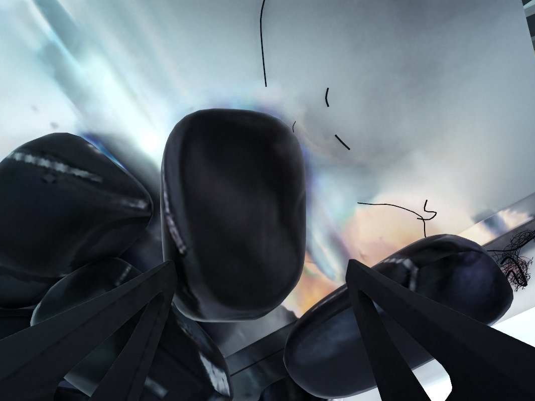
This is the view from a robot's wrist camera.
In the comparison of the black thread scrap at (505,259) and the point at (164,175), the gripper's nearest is the point at (164,175).
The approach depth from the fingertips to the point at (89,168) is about 2.3cm.
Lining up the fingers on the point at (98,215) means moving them 8.5cm left and 2.6cm up.
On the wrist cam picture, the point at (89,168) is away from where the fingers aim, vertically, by 4.8cm up.
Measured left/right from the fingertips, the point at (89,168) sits 8.9cm left.
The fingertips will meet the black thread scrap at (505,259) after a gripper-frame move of 18.0cm right, 2.7cm down and 3.5cm forward.
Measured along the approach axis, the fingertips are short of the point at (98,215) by 1.3cm.
